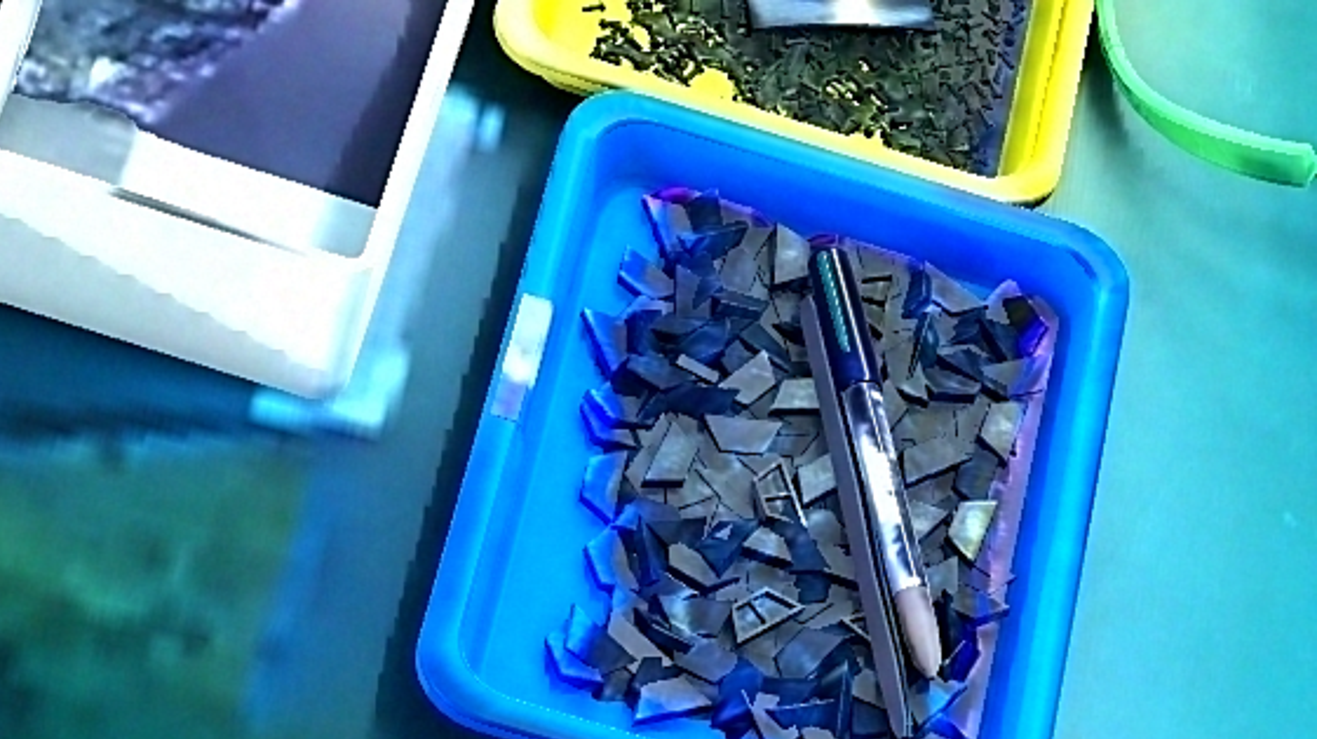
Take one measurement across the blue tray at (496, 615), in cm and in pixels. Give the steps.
Actual size ≈ 17.8 cm
Edges: (488, 393), (1082, 562)
Size in pixels = √((1082 − 488)² + (562 − 393)²) = 618 px
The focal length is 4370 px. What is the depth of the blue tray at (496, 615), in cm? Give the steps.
Distance from the camera = focal length × actual size / size in pixels = 4370 × 17.8 / 618 = 125.9 cm
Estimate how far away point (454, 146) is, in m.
1.338
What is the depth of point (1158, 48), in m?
1.414
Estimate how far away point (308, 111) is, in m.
1.316
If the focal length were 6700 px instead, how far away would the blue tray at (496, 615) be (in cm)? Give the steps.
Distance from the camera = focal length × actual size / size in pixels = 6700 × 17.8 / 618 = 193.0 cm
